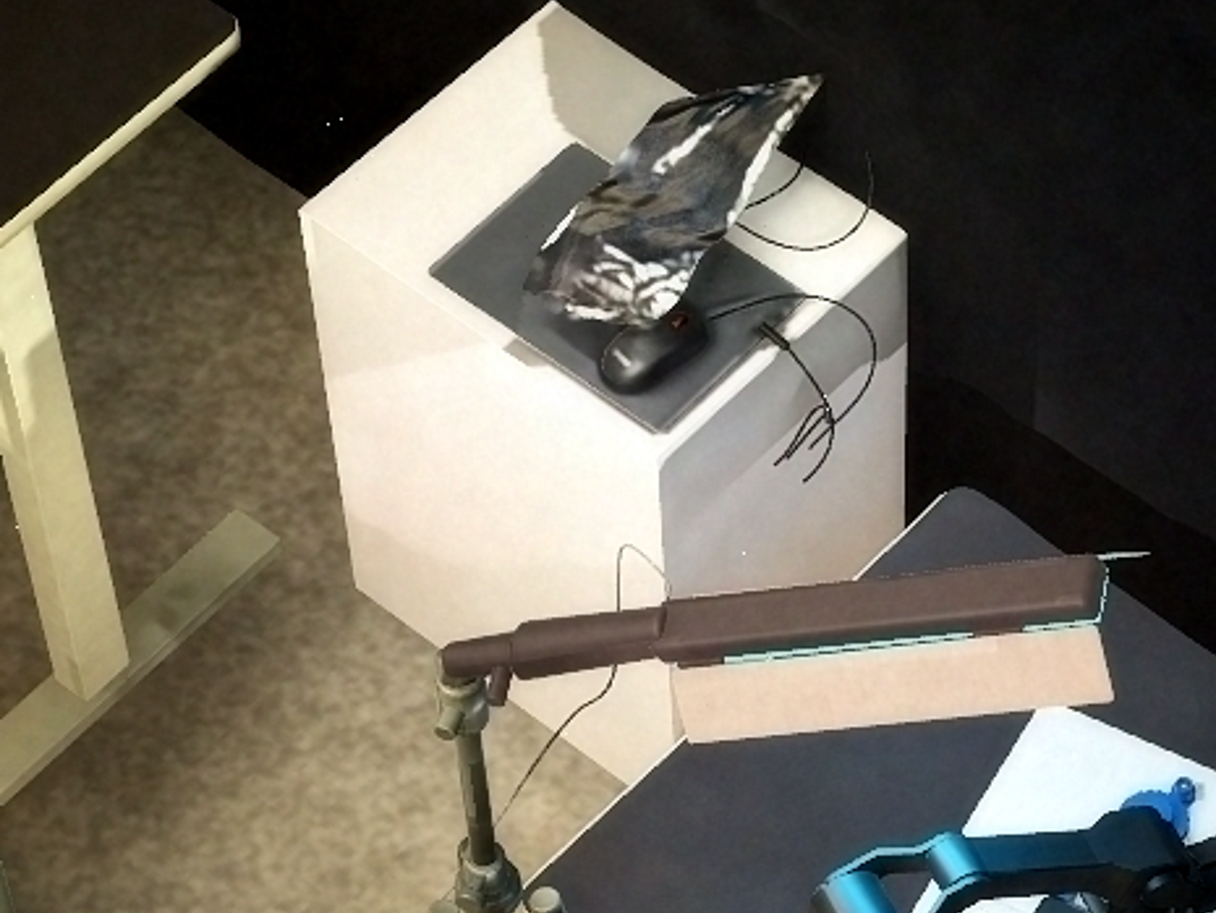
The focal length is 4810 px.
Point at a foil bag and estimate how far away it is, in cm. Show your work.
Location: (717, 137)
Opposite edges: (577, 313), (761, 84)
Apparent size = sqrt((761 - 577)**2 + (313 - 84)**2) = 294 px
Physical size ~ 29.0 cm
Distance = focal length * physical size / apparent size = 4810 * 29.0 / 294 = 474.5 cm
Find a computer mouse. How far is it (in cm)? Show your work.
Location: (636, 364)
Opposite edges: (601, 367), (706, 329)
Apparent size = sqrt((706 - 601)**2 + (367 - 329)**2) = 112 px
Physical size ~ 11.1 cm
Distance = focal length * physical size / apparent size = 4810 * 11.1 / 112 = 476.7 cm
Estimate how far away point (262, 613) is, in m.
5.371
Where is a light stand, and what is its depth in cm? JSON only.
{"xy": [791, 626], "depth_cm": 352.9}
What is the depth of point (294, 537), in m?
5.429
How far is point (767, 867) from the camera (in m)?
4.143
